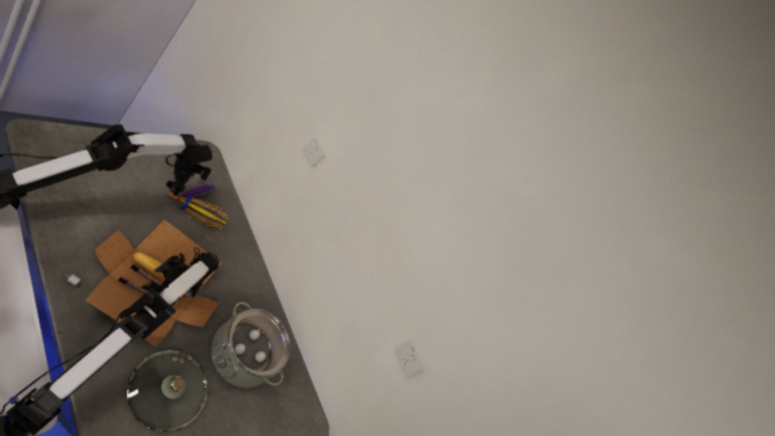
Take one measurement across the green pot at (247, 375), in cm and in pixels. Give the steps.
True size ≈ 26.4 cm
Edges: (238, 386), (264, 309)
Apparent size = sqrt((264 - 238)^2 + (386 - 309)^2) = 81 px
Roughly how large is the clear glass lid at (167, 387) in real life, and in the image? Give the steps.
True size ≈ 23.5 cm
Edges: (167, 350), (167, 430)
Apparent size = 430 - 350 = 80 px
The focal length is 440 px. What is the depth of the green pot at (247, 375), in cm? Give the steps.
Distance from the camera = focal length * true size / apparent size = 440 * 26.4 / 81 = 143.4 cm
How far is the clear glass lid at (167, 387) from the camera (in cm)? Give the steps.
Distance from the camera = focal length * true size / apparent size = 440 * 23.5 / 80 = 129.2 cm
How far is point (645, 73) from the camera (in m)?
1.053
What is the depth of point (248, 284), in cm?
175.7
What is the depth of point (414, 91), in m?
1.423
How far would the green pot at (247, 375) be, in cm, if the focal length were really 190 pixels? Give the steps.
Distance from the camera = focal length * true size / apparent size = 190 * 26.4 / 81 = 61.9 cm
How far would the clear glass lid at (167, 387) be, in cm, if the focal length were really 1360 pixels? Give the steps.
Distance from the camera = focal length * true size / apparent size = 1360 * 23.5 / 80 = 399.5 cm
